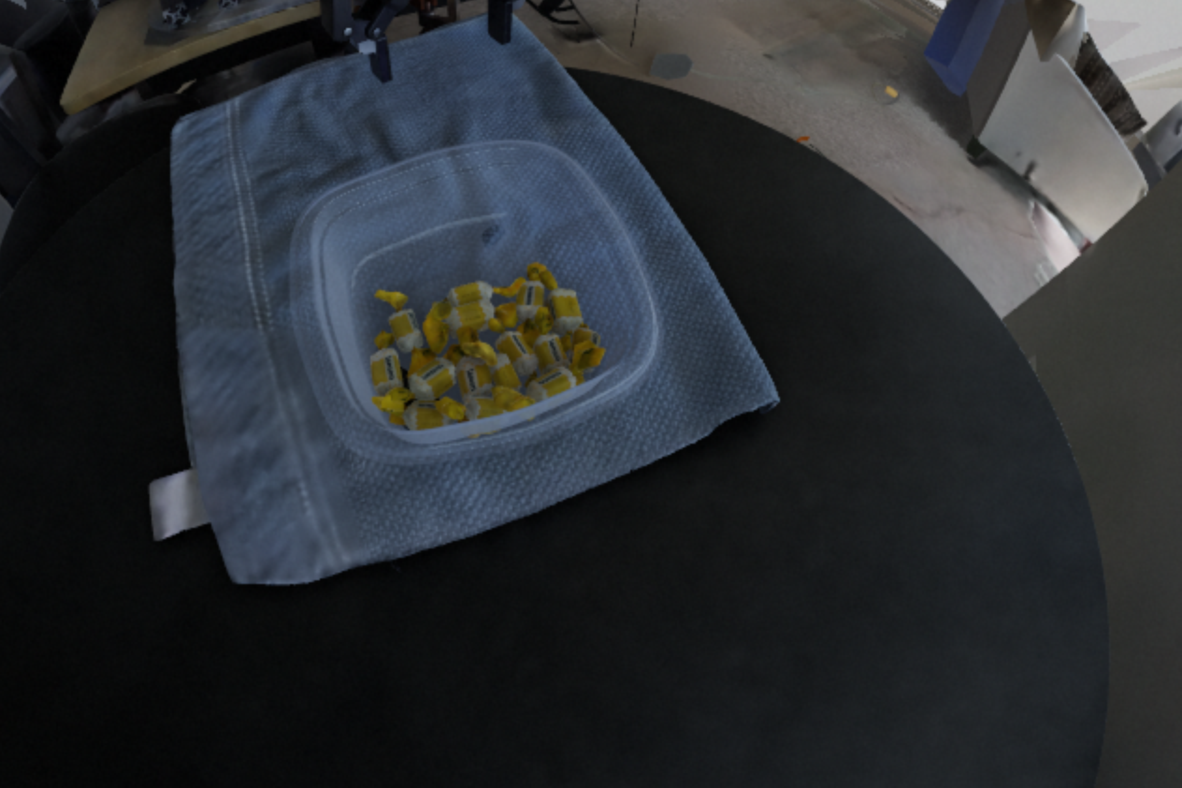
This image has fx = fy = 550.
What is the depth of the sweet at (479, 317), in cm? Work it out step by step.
Real size ~ 5.3 cm
Edges: (426, 337), (516, 305)
Size in the image = sqrt((516 - 426)**2 + (337 - 305)**2) = 96 px
Distance = focal length * real size / size in the image = 550 * 5.3 / 96 = 30.4 cm
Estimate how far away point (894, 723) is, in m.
0.23
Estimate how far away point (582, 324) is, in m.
0.30
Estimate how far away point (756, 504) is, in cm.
28.4
